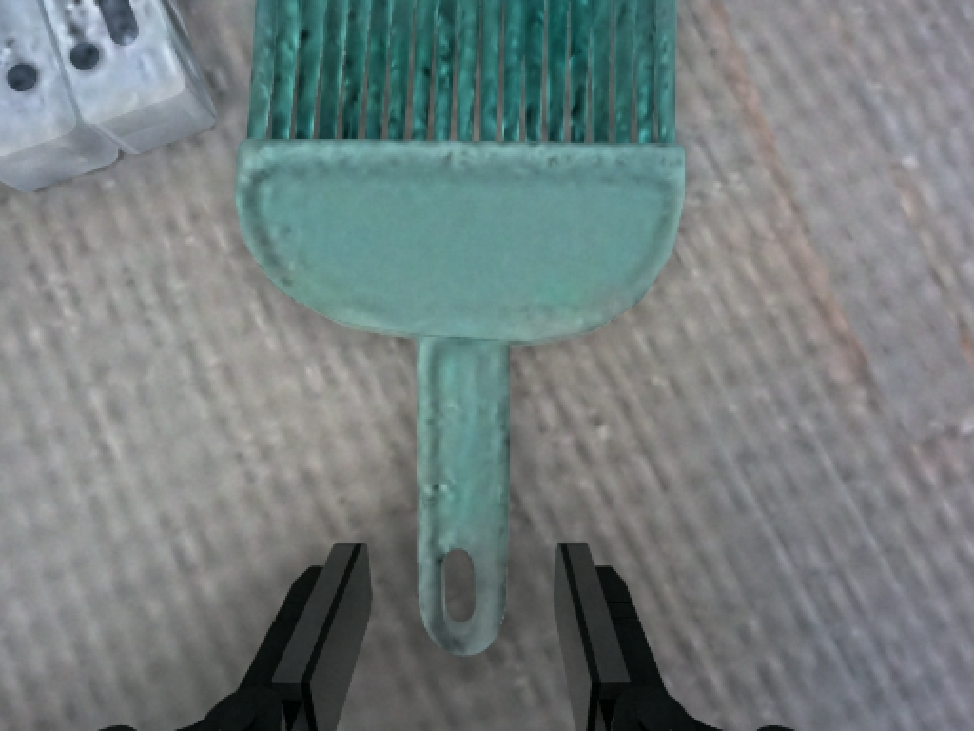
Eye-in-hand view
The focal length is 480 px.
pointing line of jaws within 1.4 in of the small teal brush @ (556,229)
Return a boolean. false
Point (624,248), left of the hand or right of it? Right.
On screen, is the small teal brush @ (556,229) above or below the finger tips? The small teal brush @ (556,229) appears above the finger tips in the photo.
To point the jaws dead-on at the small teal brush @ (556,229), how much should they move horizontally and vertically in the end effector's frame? Go 1.0 in right and 3.1 in up.
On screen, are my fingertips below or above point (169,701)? The fingertips appear above point (169,701) in the photo.
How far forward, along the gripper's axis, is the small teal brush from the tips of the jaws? The small teal brush is 1.7 in ahead.
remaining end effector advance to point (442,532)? I'd say 0.5 in.
